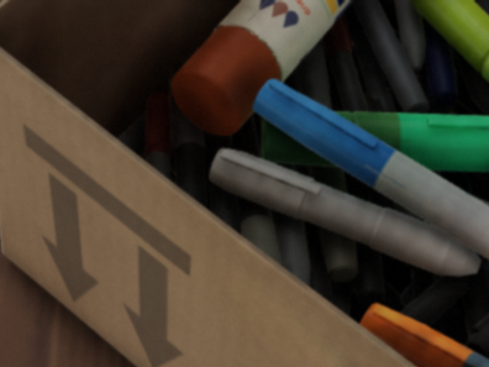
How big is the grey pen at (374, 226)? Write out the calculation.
True size ~ 8.2 cm
Edges: (212, 162), (479, 267)
Apparent size = sqrt((479 - 212)**2 + (267 - 162)**2) = 287 px
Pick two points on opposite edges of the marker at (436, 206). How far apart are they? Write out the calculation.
True size ~ 1.3 cm
Edges: (427, 222), (451, 182)
Apparent size = sqrt((451 - 427)**2 + (222 - 182)**2) = 47 px
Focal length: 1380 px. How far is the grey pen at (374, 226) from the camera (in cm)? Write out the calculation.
Depth = focal length * true size / apparent size = 1380 * 8.2 / 287 = 39.4 cm
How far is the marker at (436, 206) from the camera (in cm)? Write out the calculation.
Depth = focal length * true size / apparent size = 1380 * 1.3 / 47 = 38.2 cm
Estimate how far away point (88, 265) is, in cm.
39.3
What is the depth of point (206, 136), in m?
0.425
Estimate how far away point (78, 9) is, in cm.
38.5
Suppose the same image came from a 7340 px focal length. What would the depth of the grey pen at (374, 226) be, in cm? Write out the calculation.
Depth = focal length * true size / apparent size = 7340 * 8.2 / 287 = 209.7 cm
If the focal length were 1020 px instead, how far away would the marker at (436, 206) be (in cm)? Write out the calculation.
Depth = focal length * true size / apparent size = 1020 * 1.3 / 47 = 28.2 cm
